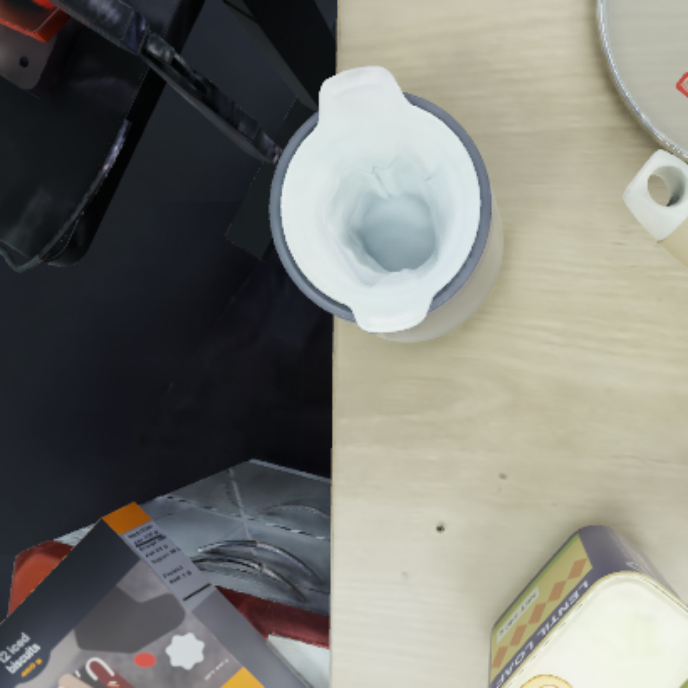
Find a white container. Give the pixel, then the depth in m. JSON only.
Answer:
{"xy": [370, 245], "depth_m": 0.297}

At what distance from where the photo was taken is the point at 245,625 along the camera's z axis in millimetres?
522

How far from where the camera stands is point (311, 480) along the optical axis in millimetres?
1036

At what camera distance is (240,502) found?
2.807ft

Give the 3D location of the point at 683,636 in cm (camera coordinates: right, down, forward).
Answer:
(13.5, 11.9, 20.1)

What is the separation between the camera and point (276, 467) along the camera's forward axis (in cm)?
108.7

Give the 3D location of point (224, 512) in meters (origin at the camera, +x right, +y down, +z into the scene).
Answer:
(-0.147, 0.247, 0.810)

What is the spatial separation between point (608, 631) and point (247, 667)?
1.206ft

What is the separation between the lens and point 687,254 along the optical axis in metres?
0.206

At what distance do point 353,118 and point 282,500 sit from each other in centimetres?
73.5

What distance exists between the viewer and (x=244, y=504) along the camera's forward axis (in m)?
0.851

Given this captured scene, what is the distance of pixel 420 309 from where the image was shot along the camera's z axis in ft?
0.761

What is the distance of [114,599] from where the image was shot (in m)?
0.515
